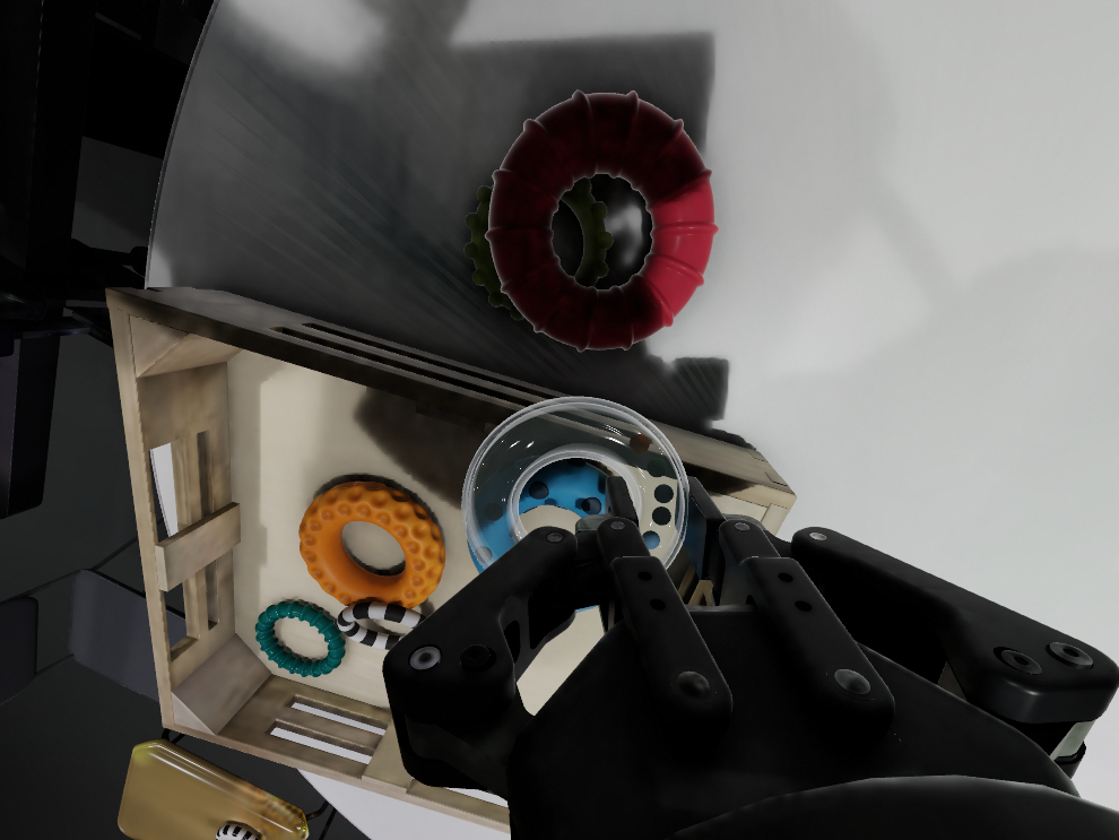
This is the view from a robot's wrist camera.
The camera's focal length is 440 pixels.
Not the length, the width: how wide is the red ring located at x=634, y=149?
=> Around 90mm
What distance separates the red ring located at x=634, y=149 from the orange ring located at x=425, y=556?
=> Around 219mm
So how far away from us is the red ring located at x=634, y=149 in this picture?
=> Around 163mm
what depth is the orange ring located at x=425, y=556 at
=> Around 250mm
